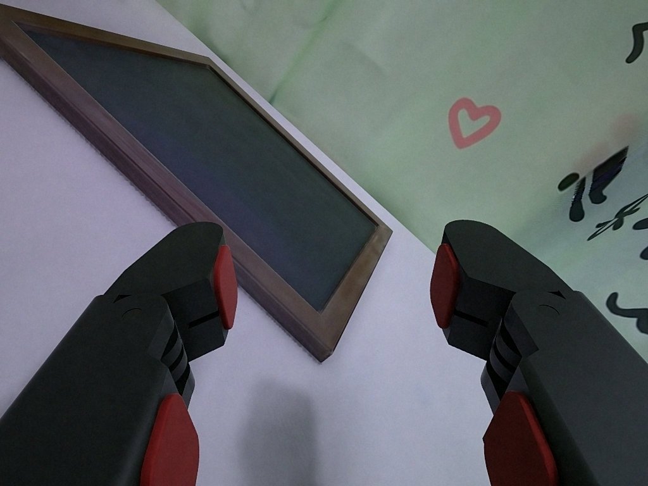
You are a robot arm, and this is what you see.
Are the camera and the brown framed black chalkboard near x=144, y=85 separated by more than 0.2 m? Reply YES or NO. YES
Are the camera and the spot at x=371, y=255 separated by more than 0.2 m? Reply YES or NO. YES
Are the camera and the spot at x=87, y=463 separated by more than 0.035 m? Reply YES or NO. YES
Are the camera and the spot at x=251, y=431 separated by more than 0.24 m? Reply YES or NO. NO
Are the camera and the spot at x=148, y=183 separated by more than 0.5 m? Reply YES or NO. NO
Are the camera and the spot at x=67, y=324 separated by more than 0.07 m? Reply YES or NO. YES
